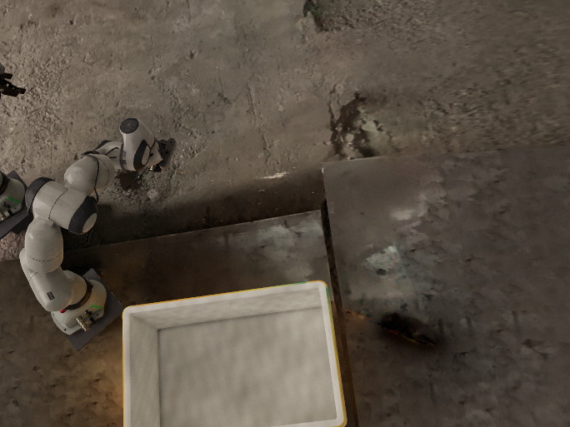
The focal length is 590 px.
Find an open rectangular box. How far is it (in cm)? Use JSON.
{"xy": [218, 396], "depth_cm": 216.6}
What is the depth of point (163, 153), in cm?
219.5
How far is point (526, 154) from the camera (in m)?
2.369
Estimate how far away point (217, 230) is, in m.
2.425
